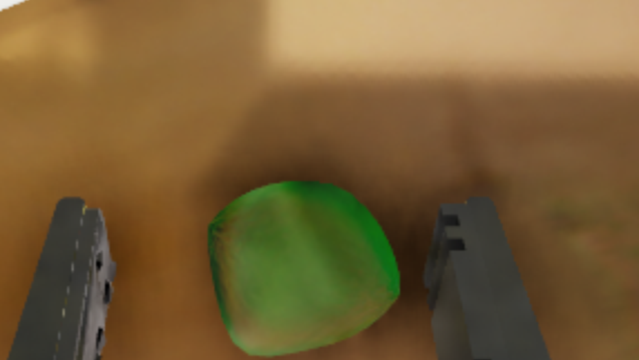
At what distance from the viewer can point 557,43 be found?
134mm

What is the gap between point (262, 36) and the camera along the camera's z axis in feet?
0.43

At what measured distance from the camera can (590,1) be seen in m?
0.14

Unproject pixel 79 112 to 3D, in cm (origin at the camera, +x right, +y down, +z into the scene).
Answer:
(-3.9, -1.1, 13.0)

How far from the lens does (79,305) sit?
0.10 meters

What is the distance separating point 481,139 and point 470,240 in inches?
1.18

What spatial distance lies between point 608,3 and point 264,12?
5.5 centimetres

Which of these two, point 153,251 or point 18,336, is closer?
point 18,336

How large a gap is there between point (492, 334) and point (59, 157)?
73 millimetres

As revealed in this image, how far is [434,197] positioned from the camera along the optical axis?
133mm

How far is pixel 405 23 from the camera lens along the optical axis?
13.3 centimetres

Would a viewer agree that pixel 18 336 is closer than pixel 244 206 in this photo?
Yes

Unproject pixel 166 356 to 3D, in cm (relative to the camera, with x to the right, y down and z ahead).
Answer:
(-2.5, 2.8, 13.0)

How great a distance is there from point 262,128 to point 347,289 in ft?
0.10

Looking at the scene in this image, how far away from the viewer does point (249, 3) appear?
13.2 cm

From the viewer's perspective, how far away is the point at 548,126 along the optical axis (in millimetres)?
134
